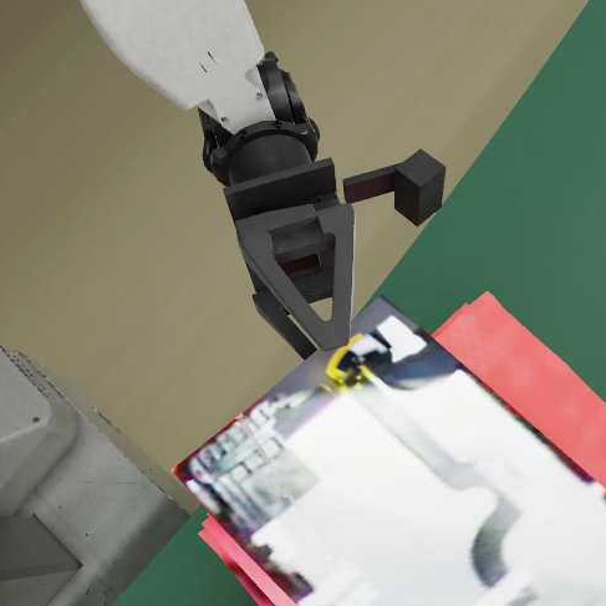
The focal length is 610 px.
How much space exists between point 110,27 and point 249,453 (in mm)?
268

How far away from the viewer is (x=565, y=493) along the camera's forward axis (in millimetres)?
296

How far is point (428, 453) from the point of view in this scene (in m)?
0.310

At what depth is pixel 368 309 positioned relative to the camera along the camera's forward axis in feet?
1.111

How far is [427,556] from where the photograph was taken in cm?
29.2

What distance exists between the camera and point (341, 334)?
0.317 meters

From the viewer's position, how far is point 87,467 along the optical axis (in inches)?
36.73

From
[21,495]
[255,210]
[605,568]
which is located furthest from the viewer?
[21,495]

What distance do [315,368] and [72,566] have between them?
0.749 meters

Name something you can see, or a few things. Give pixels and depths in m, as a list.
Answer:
- panel (329, 509): 0.304 m

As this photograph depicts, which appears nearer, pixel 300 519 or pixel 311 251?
pixel 300 519

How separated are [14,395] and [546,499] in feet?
2.623

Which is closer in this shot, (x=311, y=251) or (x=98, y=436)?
(x=311, y=251)

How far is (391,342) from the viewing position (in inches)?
13.04

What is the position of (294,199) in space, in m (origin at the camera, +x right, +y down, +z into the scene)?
(-0.005, -0.061, 0.356)

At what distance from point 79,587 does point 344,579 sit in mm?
764

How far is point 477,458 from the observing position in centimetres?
30.7

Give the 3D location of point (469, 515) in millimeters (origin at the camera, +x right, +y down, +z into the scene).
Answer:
(87, 113, 297)
